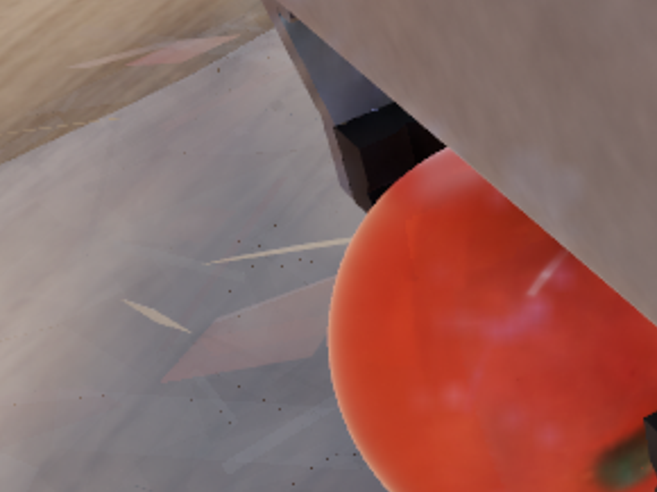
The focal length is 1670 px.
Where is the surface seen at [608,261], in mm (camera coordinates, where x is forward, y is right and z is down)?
(152, 26, 1)

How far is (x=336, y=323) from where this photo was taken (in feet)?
0.739

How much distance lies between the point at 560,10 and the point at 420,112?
48 millimetres

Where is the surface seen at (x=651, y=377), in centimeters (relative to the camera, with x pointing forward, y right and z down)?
(20.8, 4.1, 1.7)

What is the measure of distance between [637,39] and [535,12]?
0.018 meters

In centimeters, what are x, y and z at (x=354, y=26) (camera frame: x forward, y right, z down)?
(19.3, 0.3, -2.6)

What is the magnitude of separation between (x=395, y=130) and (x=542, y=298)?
57 mm

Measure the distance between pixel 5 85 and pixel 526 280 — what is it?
16.5cm

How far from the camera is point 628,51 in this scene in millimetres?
131

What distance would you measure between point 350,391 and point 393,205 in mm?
26

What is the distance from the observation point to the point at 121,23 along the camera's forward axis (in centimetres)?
35.6

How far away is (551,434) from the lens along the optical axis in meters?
0.207

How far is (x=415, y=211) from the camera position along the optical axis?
0.220 meters

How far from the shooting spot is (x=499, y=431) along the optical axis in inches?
8.15

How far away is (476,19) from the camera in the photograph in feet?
0.517

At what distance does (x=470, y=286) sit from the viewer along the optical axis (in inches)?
8.12

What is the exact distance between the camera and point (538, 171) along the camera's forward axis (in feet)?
0.520
